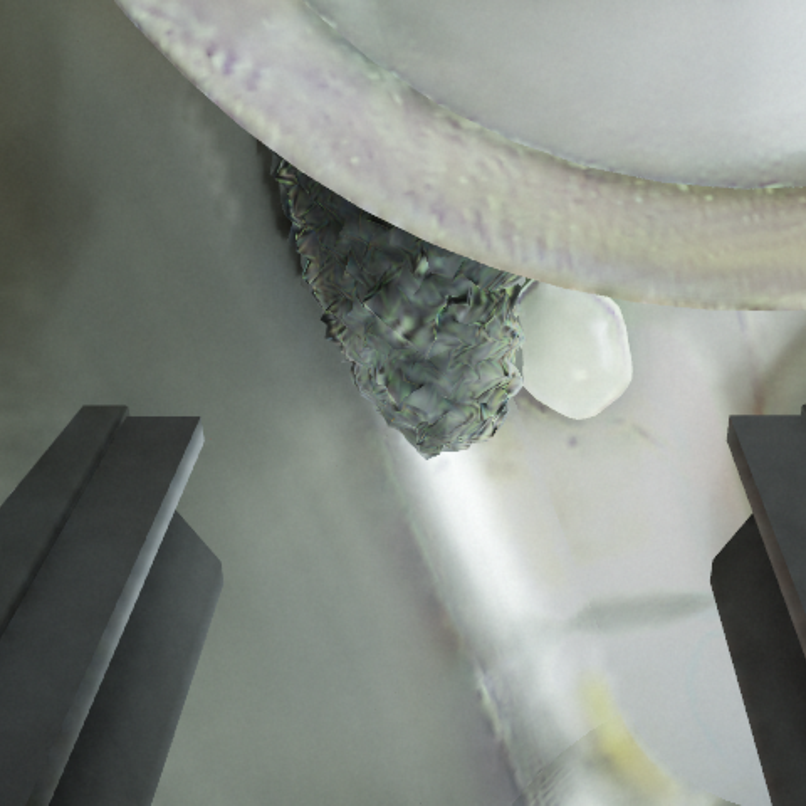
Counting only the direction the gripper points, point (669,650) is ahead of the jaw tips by 9 centimeters.
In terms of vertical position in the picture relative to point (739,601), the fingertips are further up.
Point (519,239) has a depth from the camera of 13 centimeters.
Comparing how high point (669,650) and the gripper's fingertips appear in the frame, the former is lower.
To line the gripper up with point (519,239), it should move 1 centimeter right and 2 centimeters up.
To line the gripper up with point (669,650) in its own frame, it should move 4 centimeters right and 10 centimeters down.
